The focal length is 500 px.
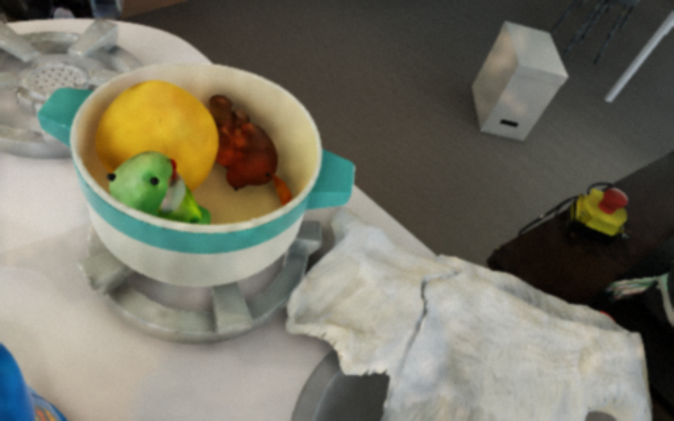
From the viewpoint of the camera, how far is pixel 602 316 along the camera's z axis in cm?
33.0

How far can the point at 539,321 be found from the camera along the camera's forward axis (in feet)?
0.939

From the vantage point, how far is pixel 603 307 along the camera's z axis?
78.7cm

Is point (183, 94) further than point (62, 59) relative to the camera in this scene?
No

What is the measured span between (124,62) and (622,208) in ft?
2.770

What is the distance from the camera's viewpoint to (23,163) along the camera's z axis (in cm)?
32.2

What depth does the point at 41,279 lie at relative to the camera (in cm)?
27.6

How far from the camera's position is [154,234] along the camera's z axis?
22.2 centimetres

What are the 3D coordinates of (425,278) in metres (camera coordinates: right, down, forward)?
(0.052, 0.040, 0.293)

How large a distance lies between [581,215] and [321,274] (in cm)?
72.3

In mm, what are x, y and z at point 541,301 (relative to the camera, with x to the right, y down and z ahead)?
(128, 57, 313)

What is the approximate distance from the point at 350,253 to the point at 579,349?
0.138 m

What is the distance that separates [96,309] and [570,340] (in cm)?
26.3

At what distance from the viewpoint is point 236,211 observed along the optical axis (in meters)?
0.303

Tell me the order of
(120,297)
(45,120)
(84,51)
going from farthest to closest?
(84,51) > (120,297) > (45,120)

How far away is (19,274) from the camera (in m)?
0.275

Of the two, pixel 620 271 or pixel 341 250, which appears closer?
pixel 341 250
